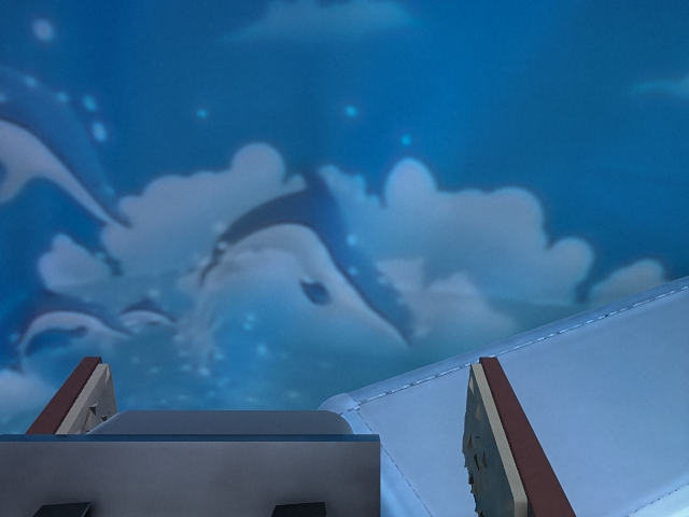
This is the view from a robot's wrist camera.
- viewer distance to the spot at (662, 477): 20 cm.
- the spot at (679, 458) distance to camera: 21 cm.
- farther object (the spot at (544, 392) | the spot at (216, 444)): The spot at (544, 392).
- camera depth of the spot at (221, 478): 5 cm.
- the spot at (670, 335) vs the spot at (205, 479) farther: The spot at (670, 335).
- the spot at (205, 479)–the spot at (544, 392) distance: 20 cm.
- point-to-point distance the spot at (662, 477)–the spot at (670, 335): 8 cm.
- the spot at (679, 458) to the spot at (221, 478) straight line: 20 cm.
